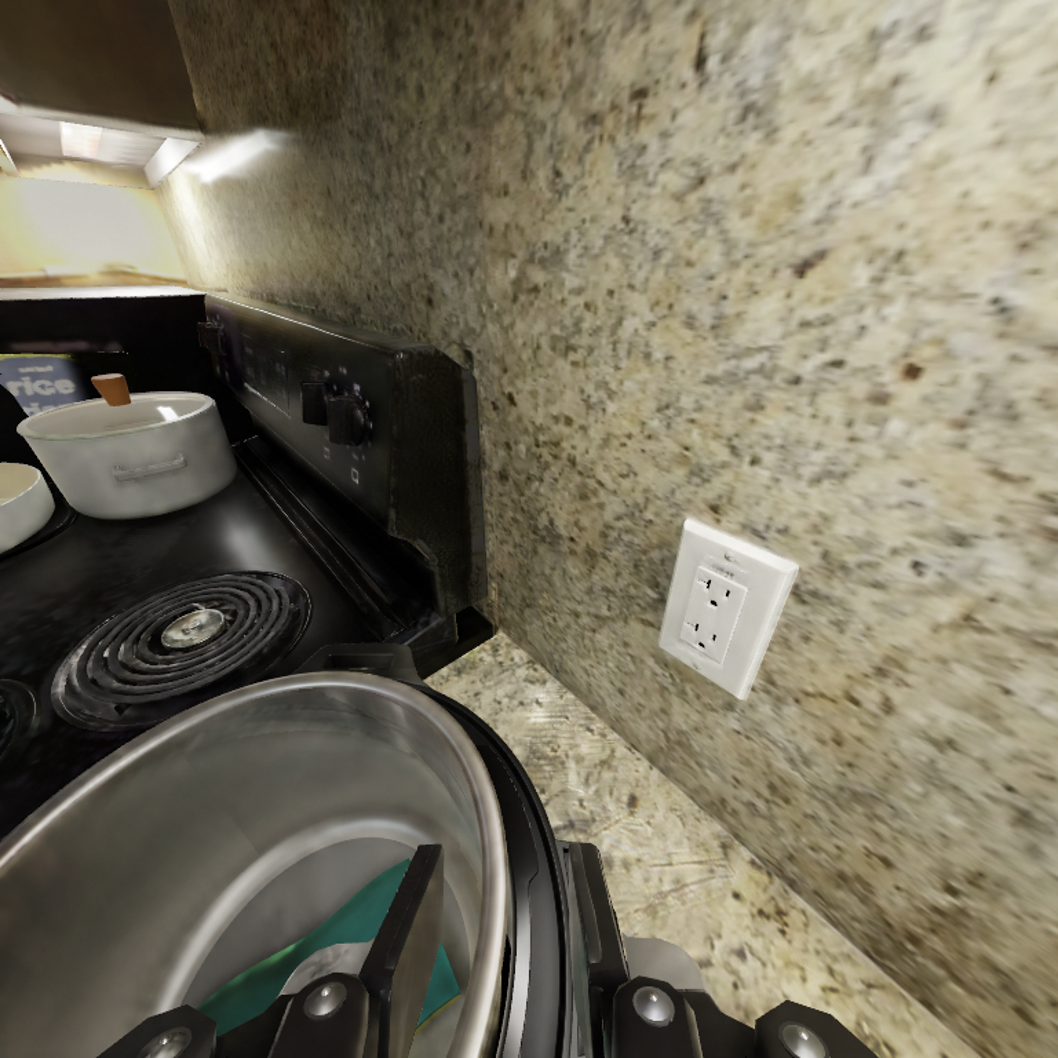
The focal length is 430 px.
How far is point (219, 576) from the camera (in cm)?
55.7
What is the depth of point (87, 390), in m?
0.80
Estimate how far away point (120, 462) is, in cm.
59.9
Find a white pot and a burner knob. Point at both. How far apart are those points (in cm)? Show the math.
White pot: pixel (145, 464), depth ≈ 61.6 cm
Burner knob: pixel (342, 429), depth ≈ 38.5 cm
Offset in the image plane ≈ 38.3 cm
Depth offset = 61.6 − 38.5 = 23.1 cm
Total distance = √(offset in the image plane² + depth offset²) = √(38.3² + 23.1²) = 44.7 cm
